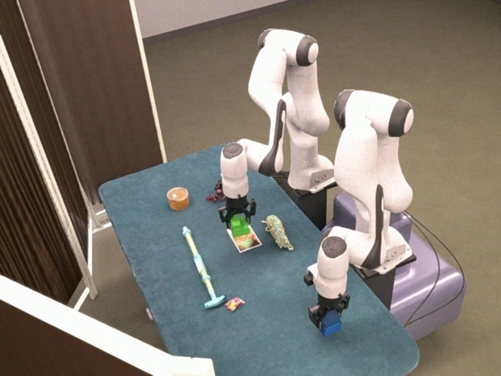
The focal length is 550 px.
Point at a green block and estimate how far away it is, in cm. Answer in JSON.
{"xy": [241, 222], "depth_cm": 197.9}
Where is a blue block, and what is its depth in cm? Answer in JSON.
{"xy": [335, 322], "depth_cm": 169.0}
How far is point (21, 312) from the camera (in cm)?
65.5
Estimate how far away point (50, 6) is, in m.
2.557
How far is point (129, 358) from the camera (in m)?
0.565
